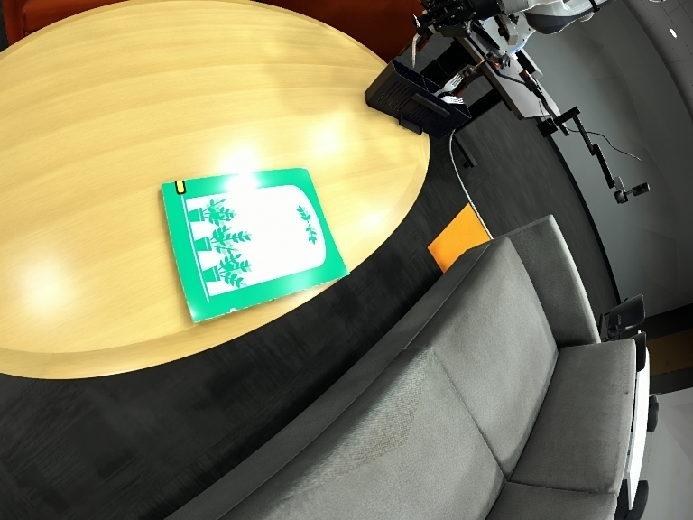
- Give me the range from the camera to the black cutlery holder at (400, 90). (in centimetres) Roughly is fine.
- 59 cm
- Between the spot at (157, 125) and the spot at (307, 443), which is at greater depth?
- the spot at (307, 443)
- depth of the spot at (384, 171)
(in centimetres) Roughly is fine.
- 59 cm
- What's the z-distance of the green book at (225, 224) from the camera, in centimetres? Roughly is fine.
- 38 cm
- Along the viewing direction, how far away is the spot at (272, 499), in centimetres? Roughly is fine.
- 41 cm
